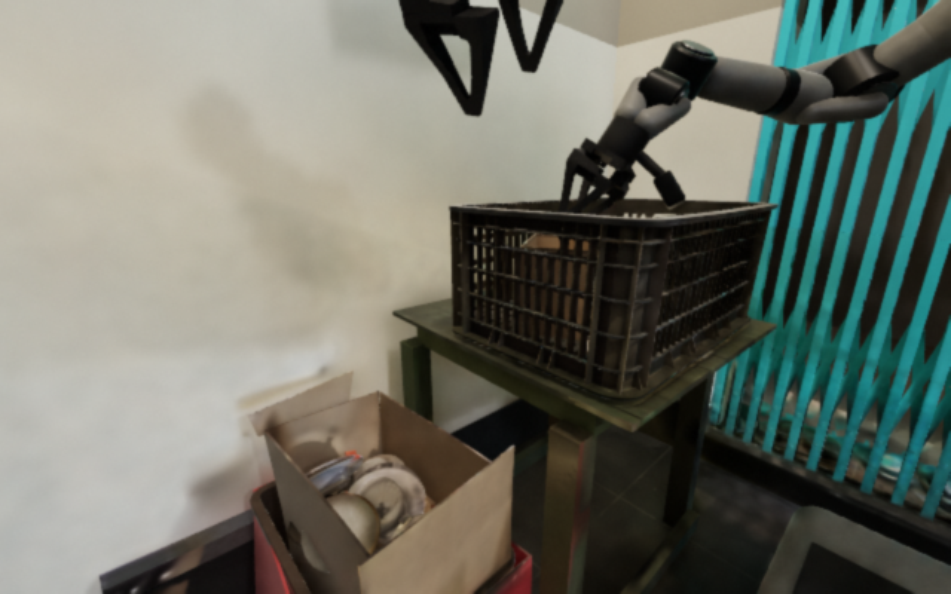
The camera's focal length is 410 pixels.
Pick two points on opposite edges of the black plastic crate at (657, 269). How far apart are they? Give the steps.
Real size ≈ 51.9 cm
Edges: (451, 299), (750, 299)
Apparent size = 750 − 451 = 299 px
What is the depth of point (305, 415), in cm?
63.4
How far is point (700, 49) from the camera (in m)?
0.529
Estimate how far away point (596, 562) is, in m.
0.845
